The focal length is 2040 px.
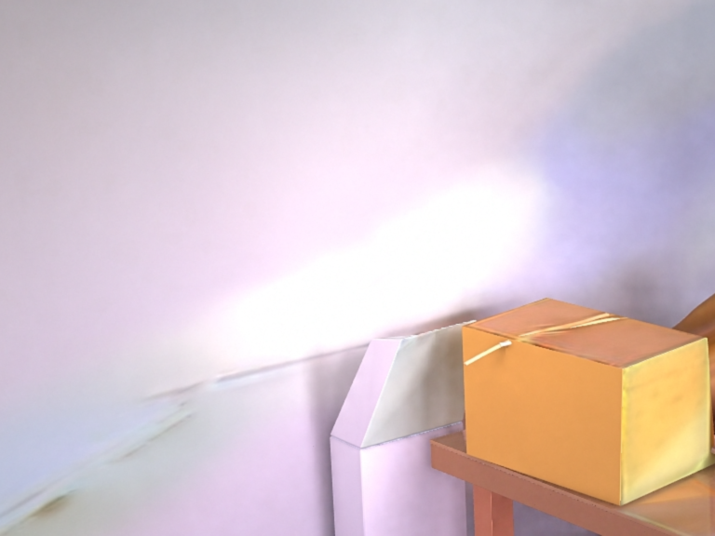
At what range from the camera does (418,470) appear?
3709 mm

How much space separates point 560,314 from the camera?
3.582 m

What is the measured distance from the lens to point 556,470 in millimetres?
3426

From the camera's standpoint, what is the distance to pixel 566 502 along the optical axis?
3.410 m

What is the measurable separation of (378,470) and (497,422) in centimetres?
26.5

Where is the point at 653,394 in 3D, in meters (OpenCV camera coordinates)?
(0.483, 0.206, 3.336)

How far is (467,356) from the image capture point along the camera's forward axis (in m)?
3.545

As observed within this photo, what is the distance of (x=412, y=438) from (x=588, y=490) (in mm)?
427

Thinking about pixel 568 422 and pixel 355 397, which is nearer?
pixel 568 422

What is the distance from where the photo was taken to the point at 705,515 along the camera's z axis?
3272 millimetres

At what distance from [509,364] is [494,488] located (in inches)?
9.49

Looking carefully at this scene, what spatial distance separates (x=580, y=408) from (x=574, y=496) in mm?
152

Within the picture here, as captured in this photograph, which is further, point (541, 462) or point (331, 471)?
point (331, 471)

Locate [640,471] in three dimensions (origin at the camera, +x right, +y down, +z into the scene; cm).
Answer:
(46.3, 33.3, 334.5)

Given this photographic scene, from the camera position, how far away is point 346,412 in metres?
3.645

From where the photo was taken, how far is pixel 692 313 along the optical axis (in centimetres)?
367.3
